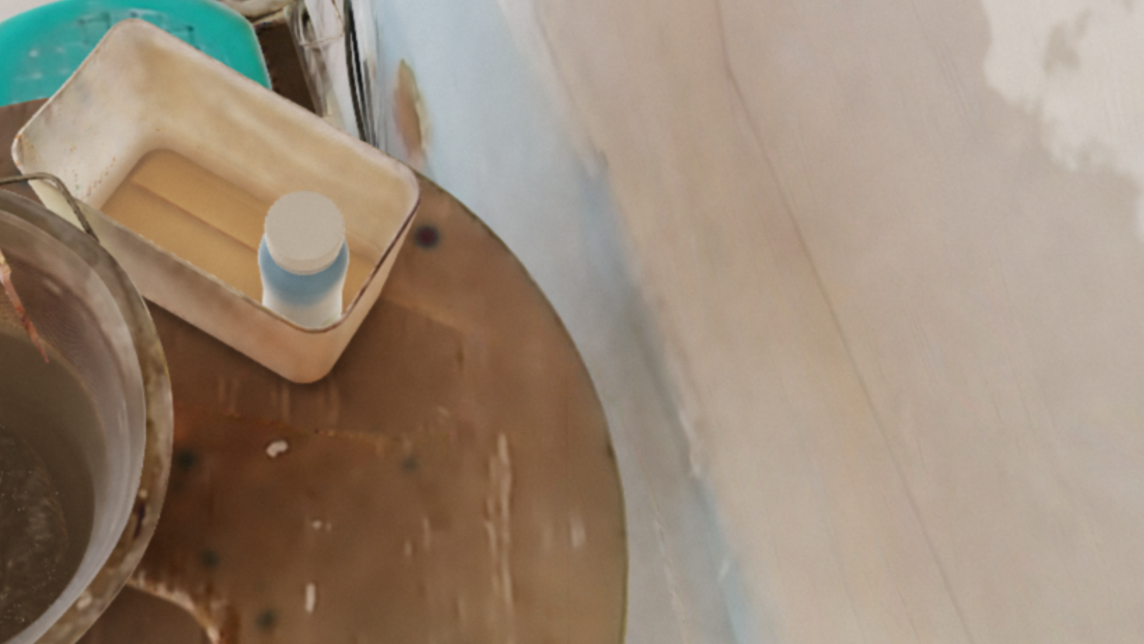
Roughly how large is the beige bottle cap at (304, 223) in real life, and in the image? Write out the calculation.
True size ≈ 4.3 cm
Edge pixels: (304, 190), (304, 270)
Size in pixels = 270 - 190 = 80 px
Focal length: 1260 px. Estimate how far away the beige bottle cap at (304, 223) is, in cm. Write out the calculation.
Depth = focal length * true size / size in pixels = 1260 * 4.3 / 80 = 67.7 cm
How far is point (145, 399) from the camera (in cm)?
60.6
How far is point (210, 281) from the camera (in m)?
0.662
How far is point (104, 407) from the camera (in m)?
0.663
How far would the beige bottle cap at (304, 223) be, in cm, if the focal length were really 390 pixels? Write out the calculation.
Depth = focal length * true size / size in pixels = 390 * 4.3 / 80 = 21.0 cm
